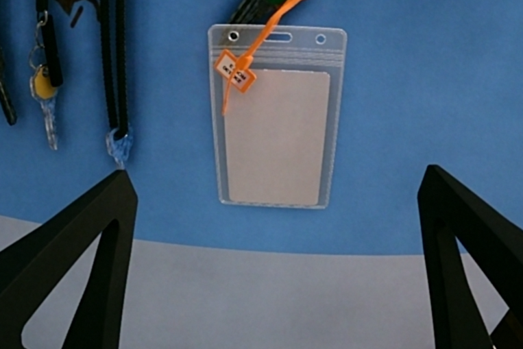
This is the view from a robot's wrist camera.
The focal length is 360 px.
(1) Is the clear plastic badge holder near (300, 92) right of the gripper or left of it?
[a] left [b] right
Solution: b
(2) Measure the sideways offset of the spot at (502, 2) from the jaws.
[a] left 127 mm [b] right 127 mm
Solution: b
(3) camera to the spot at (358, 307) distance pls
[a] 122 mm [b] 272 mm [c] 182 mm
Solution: b
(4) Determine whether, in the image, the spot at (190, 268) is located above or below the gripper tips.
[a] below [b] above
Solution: a
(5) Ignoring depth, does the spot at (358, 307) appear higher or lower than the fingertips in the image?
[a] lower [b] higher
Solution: a
